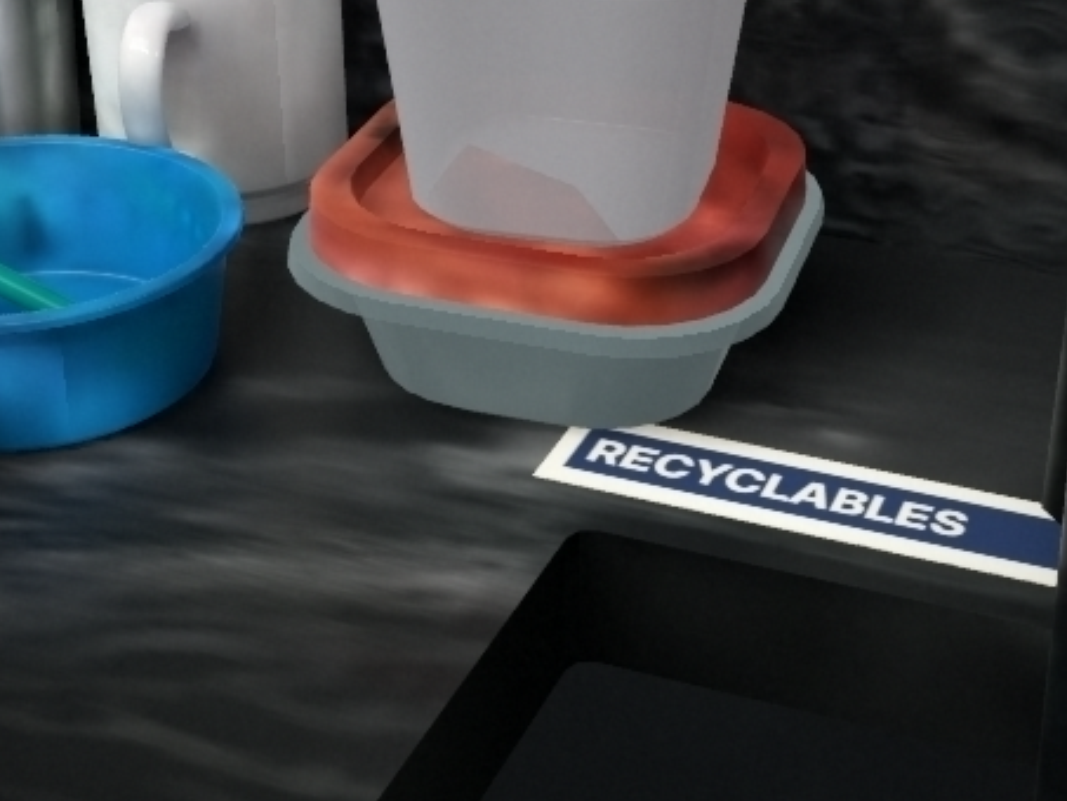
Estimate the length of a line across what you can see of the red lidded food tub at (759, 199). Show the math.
Physical size ≈ 13.4 cm
Opposite edges: (287, 262), (803, 266)
Size in the image = √((803 - 287)² + (266 - 262)²) = 516 px
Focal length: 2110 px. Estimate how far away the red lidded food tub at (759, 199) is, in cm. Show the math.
Distance from the camera = focal length · physical size / size in the image = 2110 · 13.4 / 516 = 54.8 cm
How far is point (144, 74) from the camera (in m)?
0.60
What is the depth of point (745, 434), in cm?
56.3
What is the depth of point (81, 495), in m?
0.53
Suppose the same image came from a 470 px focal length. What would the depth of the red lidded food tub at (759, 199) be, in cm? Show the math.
Distance from the camera = focal length · physical size / size in the image = 470 · 13.4 / 516 = 12.2 cm
